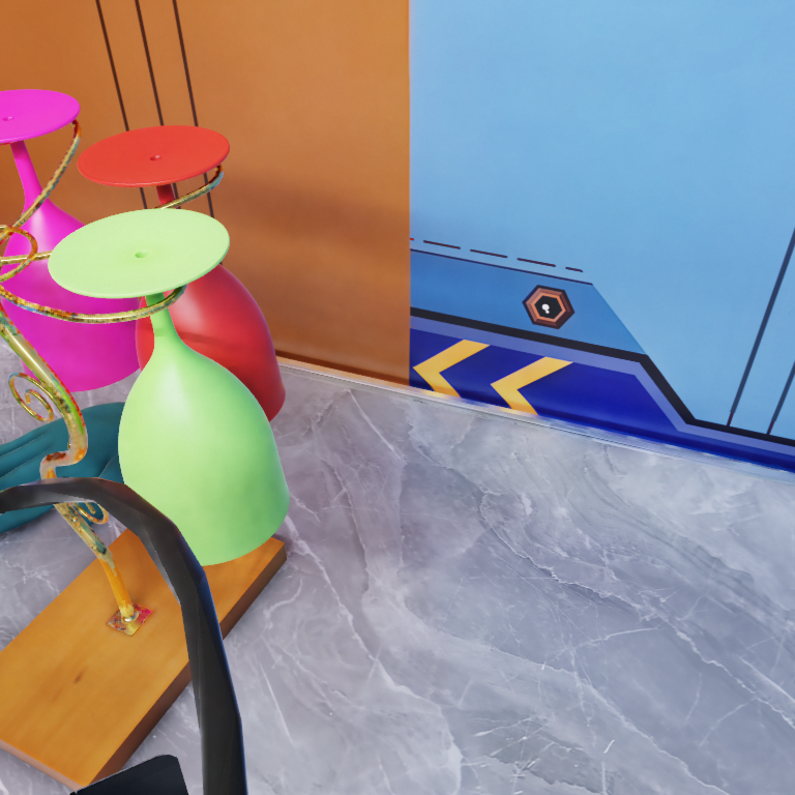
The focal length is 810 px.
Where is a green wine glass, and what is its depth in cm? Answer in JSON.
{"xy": [231, 479], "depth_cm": 40.4}
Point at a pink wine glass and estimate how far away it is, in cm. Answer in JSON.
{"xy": [37, 107], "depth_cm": 46.1}
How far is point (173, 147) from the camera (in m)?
0.43
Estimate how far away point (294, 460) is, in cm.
73.7
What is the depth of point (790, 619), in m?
0.64
